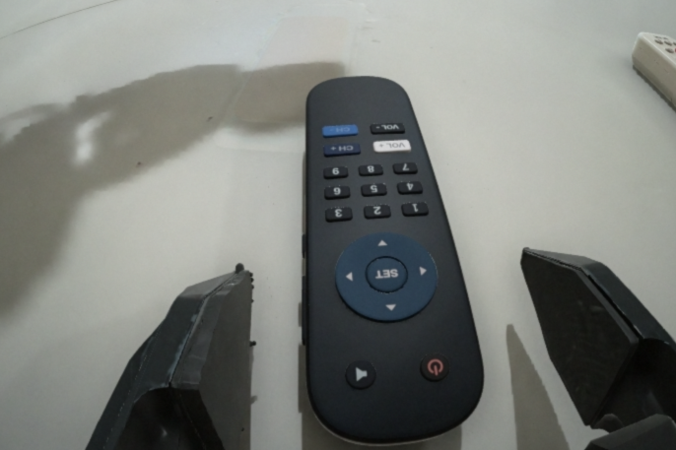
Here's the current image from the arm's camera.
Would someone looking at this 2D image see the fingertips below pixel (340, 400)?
Nope

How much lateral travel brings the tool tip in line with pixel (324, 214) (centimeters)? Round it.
2 centimeters left

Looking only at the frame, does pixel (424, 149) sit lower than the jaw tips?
Nope

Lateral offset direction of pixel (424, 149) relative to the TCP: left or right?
Right

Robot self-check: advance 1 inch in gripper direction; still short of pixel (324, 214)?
Nope

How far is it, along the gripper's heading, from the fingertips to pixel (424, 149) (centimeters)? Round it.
4 centimeters

